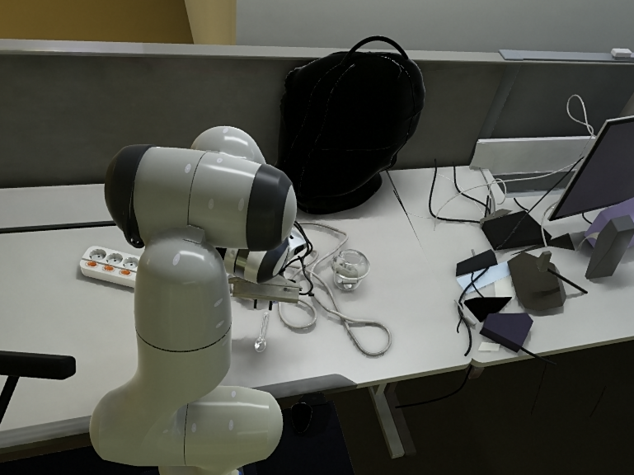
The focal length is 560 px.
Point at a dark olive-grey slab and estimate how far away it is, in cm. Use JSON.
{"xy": [541, 286], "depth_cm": 162.8}
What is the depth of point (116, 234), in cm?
148.5
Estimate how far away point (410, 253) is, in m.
1.650
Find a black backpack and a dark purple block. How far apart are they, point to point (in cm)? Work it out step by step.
Black backpack: at (383, 97), depth ≈ 145.0 cm
Dark purple block: at (510, 334), depth ≈ 148.6 cm
Gap in the image plane ≈ 70.3 cm
Depth gap = 148.6 - 145.0 = 3.6 cm
Total distance = √(gap in the image plane² + depth gap²) = √(70.3² + 3.6²) = 70.4 cm
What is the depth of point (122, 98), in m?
1.412
